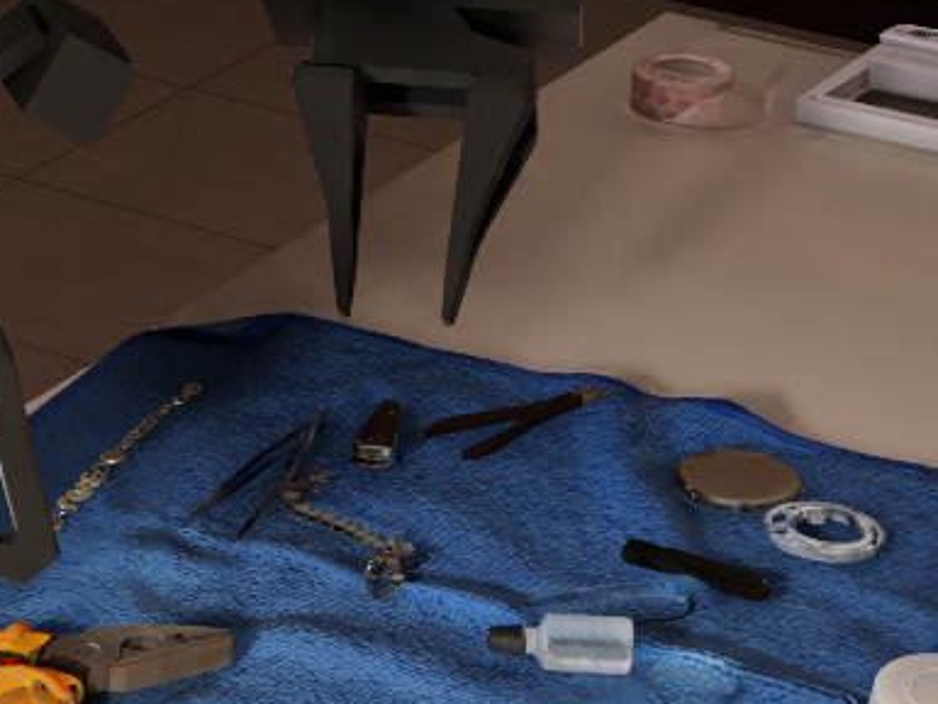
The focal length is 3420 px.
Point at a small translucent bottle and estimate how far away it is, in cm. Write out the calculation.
Position in the image: (583, 644)
Edge pixels: (526, 640), (633, 646)
Apparent size = √((633 − 526)² + (646 − 640)²) = 107 px
True size ≈ 3.1 cm
Depth = focal length × true size ÷ apparent size = 3420 × 3.1 ÷ 107 = 99.1 cm
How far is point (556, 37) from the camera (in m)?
1.11
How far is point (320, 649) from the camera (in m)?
1.02
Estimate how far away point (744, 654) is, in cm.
102.5
